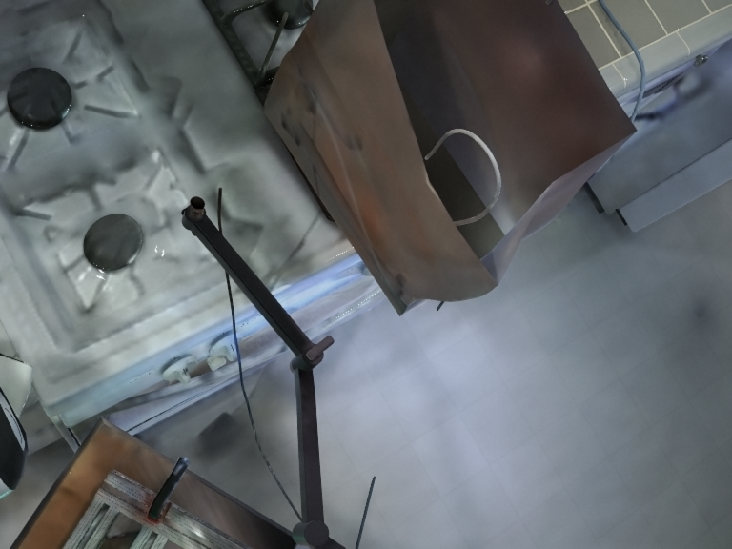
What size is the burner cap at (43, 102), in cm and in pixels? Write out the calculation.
Physical size ≈ 8.8 cm
Endpoints: (16, 75), (62, 121)
Size in pixels = sqrt((62 - 16)^2 + (121 - 75)^2) = 65 px
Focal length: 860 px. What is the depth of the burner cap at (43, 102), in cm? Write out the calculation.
Depth = focal length * physical size / size in pixels = 860 * 8.8 / 65 = 116.4 cm
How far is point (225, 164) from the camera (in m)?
1.220
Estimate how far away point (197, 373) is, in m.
1.456
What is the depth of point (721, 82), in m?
1.876
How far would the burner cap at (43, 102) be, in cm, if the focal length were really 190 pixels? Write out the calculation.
Depth = focal length * physical size / size in pixels = 190 * 8.8 / 65 = 25.7 cm
